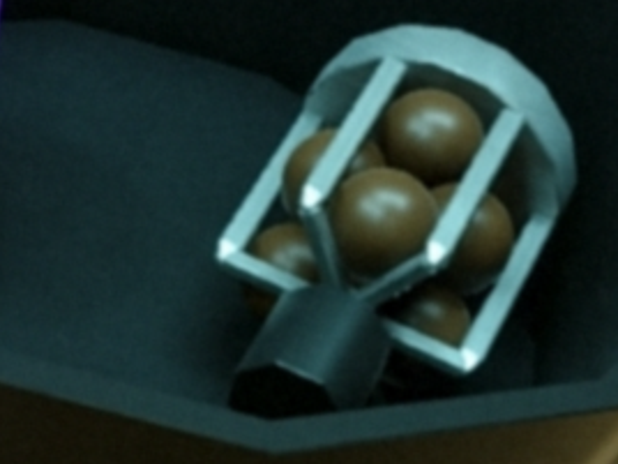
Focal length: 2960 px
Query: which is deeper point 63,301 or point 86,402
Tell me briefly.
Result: Point 63,301.
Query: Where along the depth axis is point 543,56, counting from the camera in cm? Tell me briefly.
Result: Depth: 32.8 cm.
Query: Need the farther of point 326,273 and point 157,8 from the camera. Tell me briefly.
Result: Farther: point 157,8
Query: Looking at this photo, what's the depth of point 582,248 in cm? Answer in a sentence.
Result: The camera is 32.0 cm from point 582,248.
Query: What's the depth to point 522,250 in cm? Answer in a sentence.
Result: I'd say 31.1 cm.
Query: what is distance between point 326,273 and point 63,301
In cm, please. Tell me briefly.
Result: Around 3.1 cm, point to point.
